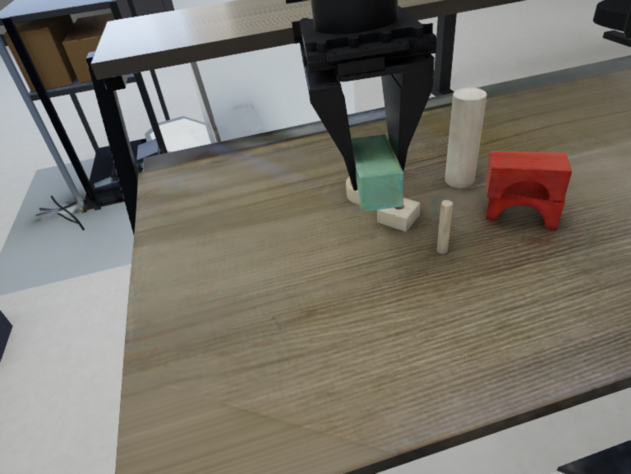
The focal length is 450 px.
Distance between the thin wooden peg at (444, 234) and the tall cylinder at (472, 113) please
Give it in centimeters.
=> Measured in 3D, the distance from the thin wooden peg at (444, 234) to the tall cylinder at (472, 113) is 12 centimeters.
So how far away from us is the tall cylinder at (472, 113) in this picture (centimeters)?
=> The tall cylinder at (472, 113) appears at a camera distance of 40 centimeters.
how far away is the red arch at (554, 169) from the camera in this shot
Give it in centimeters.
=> The range from the camera to the red arch at (554, 169) is 36 centimeters.
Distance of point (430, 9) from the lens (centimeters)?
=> The camera's distance to point (430, 9) comes out to 50 centimeters.
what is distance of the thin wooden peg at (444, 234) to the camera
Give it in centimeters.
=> The camera sees the thin wooden peg at (444, 234) at a depth of 37 centimeters.
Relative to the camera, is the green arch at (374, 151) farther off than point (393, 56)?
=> Yes
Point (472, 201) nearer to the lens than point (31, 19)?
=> Yes
